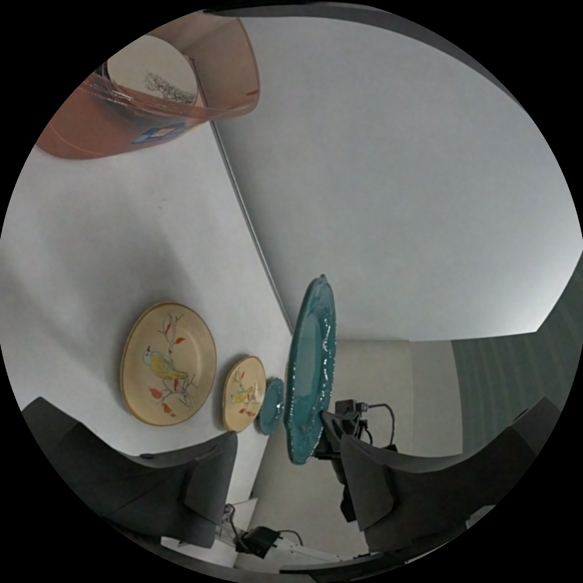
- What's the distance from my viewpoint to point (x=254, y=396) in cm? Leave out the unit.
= 52.4
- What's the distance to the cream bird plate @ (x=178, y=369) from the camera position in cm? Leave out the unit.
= 29.5
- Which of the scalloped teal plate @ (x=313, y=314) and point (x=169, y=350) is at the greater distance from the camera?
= point (x=169, y=350)
